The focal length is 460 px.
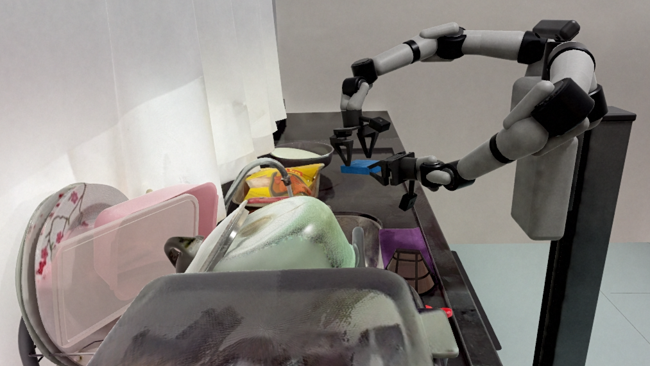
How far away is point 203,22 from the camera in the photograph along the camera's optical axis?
1.095m

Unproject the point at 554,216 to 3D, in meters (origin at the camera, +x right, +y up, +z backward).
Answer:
(0.594, -0.087, -1.191)

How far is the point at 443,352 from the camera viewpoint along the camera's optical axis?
29.3 centimetres

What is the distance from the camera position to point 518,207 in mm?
1291

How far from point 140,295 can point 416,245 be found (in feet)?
2.996

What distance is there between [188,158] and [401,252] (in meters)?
0.489

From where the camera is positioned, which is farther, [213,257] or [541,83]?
[541,83]

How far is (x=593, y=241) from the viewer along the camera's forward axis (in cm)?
124.7

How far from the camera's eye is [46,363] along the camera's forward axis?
575 millimetres

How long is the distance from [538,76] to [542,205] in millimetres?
355

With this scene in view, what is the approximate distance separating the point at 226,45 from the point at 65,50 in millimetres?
564

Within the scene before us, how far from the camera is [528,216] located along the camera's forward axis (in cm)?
122.3

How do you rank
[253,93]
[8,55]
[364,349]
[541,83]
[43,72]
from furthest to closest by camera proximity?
1. [253,93]
2. [541,83]
3. [43,72]
4. [8,55]
5. [364,349]

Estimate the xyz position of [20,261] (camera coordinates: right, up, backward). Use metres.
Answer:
(-0.331, -0.085, -0.501)

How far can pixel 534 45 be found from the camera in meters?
1.228

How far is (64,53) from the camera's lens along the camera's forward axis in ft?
1.994

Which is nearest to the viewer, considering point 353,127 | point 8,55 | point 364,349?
point 364,349

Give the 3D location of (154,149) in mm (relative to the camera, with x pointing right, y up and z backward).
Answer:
(-332, 65, -902)

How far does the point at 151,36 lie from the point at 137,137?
0.599 ft

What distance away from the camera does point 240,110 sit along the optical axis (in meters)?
1.202

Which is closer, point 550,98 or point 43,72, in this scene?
point 43,72

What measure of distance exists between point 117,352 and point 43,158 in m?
0.386

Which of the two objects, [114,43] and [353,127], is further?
[353,127]
